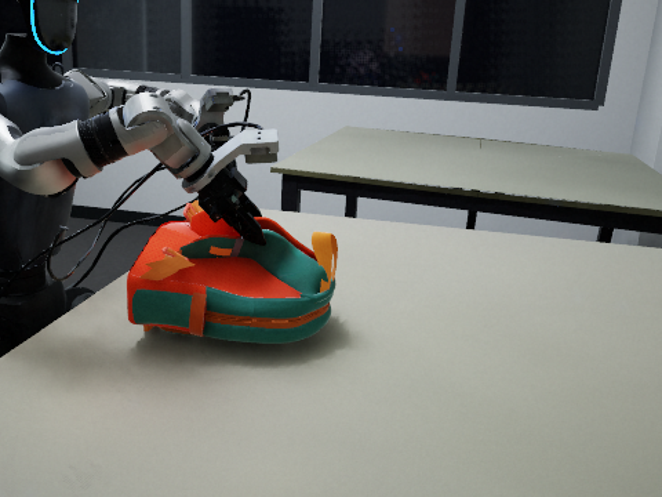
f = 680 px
Query: If I'm looking through this camera, how far away is the surface at x=661, y=177?
A. 4234mm B. 2405mm
Result: B
Query: Compute the depth difference, the surface at x=6, y=316 minus the surface at x=217, y=486.
A. 2178mm B. 484mm C. 1026mm D. 4622mm
Result: B
Query: is the surface at x=104, y=363 nearer to camera compared to the surface at x=335, y=229
A. Yes B. No
Result: A
Query: How much farther from the viewer is the surface at x=486, y=203 than the surface at x=643, y=418?
A. 1186mm B. 585mm
Result: A
Query: In three-dimensional space, how far apart are the surface at x=335, y=229 and the surface at x=661, y=177?
A. 718mm B. 1486mm
Result: B
